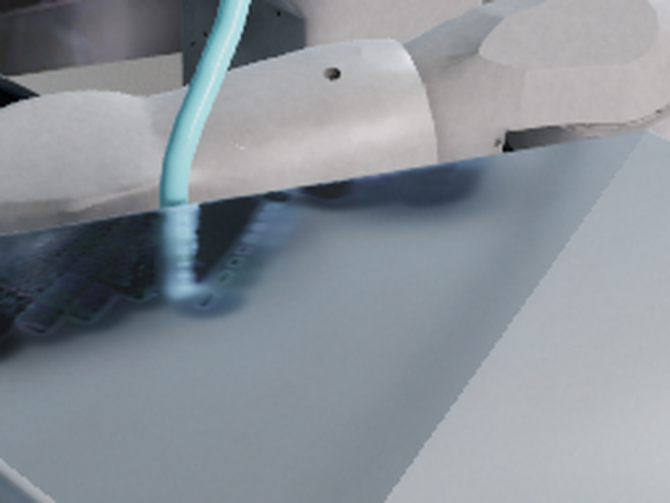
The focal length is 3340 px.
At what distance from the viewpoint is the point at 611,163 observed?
5.016ft

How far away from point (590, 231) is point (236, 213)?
15.6 centimetres

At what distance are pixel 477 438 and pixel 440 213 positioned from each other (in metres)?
0.224

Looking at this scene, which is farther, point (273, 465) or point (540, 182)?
point (540, 182)

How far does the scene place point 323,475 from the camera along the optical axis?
1239 mm

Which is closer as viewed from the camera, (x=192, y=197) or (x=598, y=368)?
(x=598, y=368)

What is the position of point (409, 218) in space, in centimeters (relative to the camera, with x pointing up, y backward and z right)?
(1.4, -146.8, 3.3)

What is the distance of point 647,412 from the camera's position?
1289 mm

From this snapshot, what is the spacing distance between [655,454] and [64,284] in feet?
0.927

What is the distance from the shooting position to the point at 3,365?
132.7 cm

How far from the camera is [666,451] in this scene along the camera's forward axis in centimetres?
125.8

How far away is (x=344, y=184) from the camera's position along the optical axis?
4.937ft

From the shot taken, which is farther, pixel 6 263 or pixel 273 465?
pixel 6 263

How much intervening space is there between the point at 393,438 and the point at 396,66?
0.661 metres

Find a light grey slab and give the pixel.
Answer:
[461, 417]

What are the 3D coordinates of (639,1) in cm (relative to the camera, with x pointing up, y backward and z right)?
(14.5, -193.2, 17.7)

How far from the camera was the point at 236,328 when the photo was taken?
1360 mm

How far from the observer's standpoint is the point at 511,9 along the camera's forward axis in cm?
192.8
